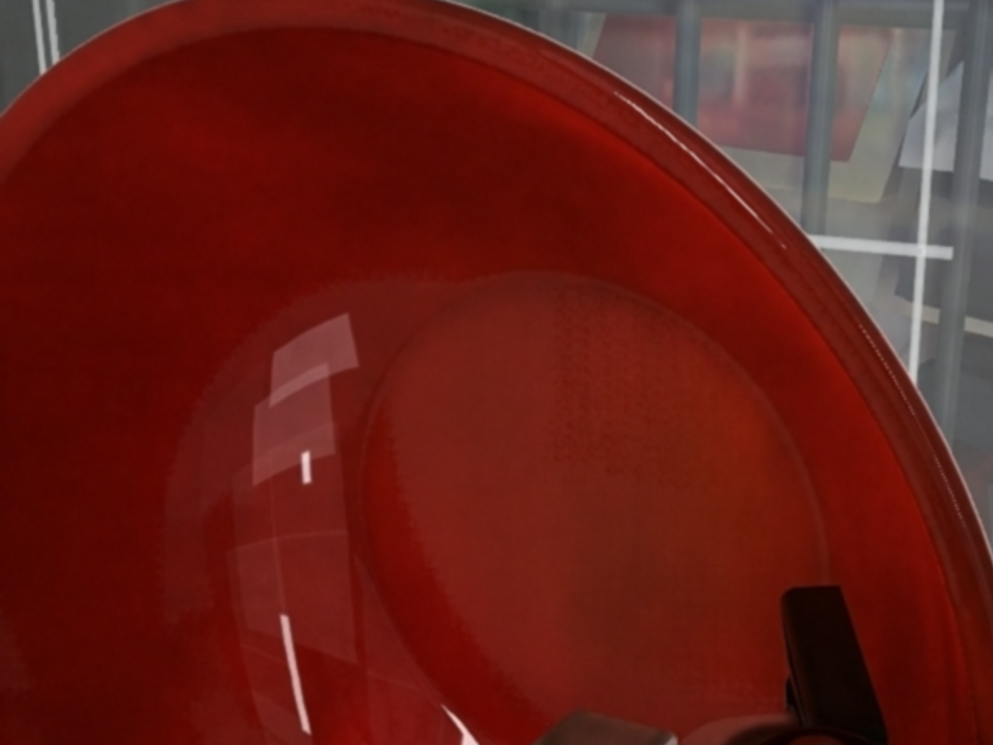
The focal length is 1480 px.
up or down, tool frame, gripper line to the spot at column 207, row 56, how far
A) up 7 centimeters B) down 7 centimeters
A) up 7 centimeters

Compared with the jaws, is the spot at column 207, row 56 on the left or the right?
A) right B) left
B) left

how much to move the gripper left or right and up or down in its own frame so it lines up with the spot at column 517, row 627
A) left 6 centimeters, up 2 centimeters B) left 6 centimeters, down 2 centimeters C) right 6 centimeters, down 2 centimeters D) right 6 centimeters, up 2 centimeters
B) left 6 centimeters, down 2 centimeters

